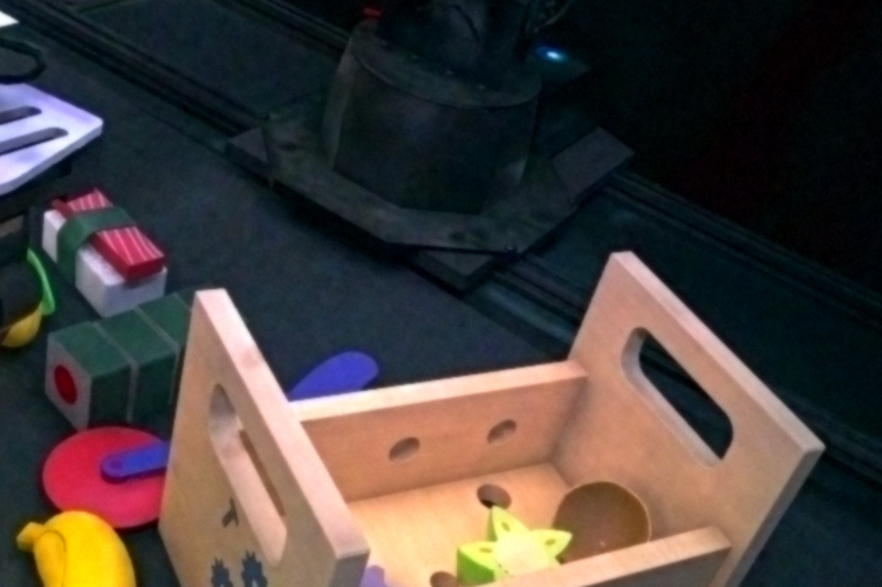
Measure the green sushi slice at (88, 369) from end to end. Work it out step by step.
True span ≈ 5.0 cm
Endpoints: (88, 320), (88, 429)
Span in pixels = 429 − 320 = 109 px
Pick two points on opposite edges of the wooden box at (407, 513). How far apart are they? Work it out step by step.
True span ≈ 25.1 cm
Endpoints: (161, 536), (806, 477)
Span in pixels = √((806 − 161)² + (536 − 477)²) = 648 px
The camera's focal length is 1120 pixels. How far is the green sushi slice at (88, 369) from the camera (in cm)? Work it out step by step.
Distance = focal length × true span / span in pixels = 1120 × 5.0 / 109 = 51.4 cm
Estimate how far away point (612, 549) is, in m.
0.508
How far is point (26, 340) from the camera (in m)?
0.533
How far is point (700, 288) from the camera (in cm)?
75.2
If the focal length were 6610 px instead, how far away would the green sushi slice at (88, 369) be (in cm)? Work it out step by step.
Distance = focal length × true span / span in pixels = 6610 × 5.0 / 109 = 303.2 cm
